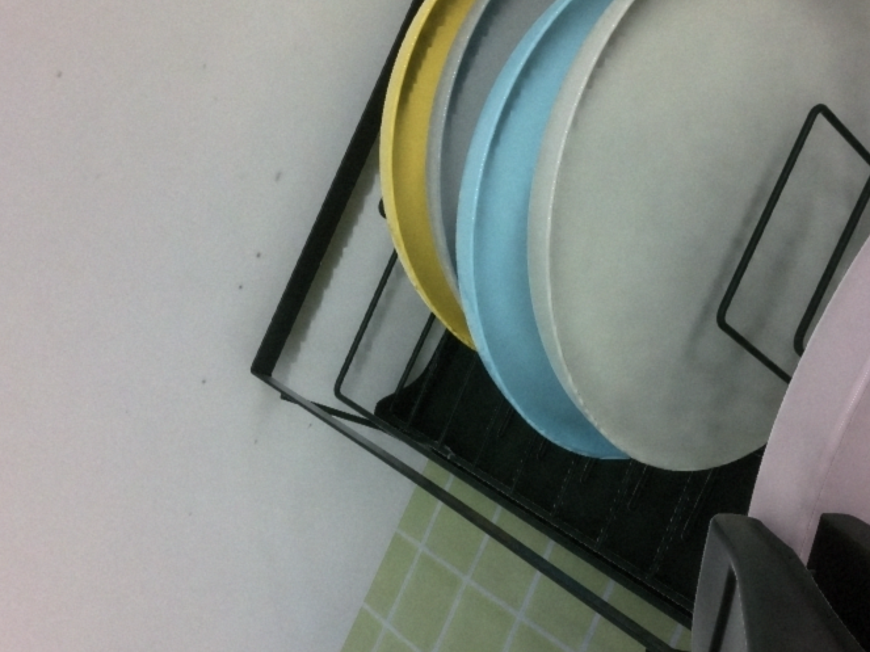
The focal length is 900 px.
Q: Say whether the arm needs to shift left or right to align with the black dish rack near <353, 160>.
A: Left.
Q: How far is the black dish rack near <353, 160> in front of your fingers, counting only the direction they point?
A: 0.347m.
